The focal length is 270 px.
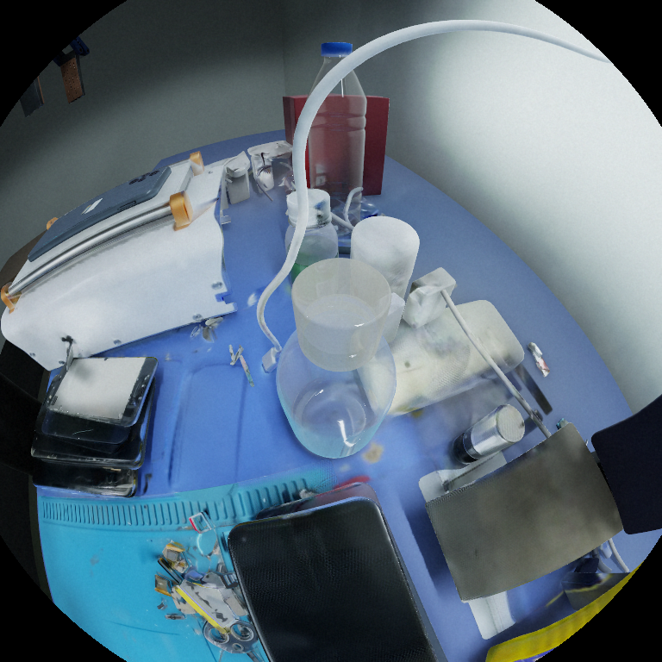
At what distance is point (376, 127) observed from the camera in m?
0.291

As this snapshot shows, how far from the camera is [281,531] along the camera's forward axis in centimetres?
9.4

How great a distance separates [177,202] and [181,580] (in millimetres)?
254

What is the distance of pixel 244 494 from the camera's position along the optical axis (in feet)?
0.474

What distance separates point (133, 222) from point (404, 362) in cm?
22.1

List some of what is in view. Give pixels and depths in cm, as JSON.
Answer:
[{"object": "white screen separator machine", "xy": [159, 259], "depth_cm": 15.7}, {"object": "white curved tube", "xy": [332, 79], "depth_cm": 4.2}]

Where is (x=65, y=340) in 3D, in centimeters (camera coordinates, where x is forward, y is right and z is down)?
(16.4, -25.2, 0.9)

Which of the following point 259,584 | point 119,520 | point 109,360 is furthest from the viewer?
point 109,360

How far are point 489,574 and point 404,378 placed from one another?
5.41 inches

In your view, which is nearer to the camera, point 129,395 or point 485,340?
point 129,395

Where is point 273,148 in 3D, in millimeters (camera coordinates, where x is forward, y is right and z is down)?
(397, -103, -328)

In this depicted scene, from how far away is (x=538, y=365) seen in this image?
19.6 centimetres

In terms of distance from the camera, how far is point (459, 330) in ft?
0.649

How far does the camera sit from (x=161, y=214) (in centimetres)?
15.1

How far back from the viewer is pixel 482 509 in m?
0.099

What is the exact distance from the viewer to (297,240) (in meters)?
0.093

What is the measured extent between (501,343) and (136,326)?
1.017 feet

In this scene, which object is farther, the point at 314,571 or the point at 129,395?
the point at 129,395
